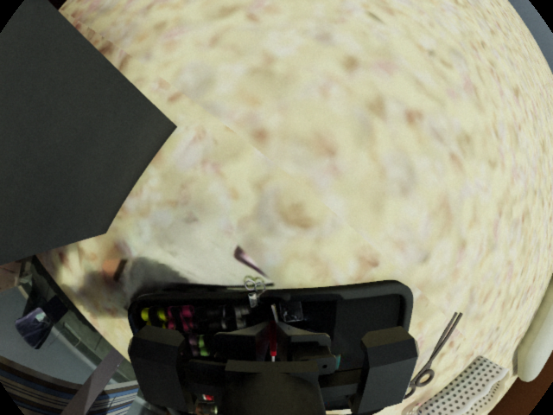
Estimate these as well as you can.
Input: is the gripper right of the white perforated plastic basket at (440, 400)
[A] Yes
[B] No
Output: B
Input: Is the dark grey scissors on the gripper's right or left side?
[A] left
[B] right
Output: B
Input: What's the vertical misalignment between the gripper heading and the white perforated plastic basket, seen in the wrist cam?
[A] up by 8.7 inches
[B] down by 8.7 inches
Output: B
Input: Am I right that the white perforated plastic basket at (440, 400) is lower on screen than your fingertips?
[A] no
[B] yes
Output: B
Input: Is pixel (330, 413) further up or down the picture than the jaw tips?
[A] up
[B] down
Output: B
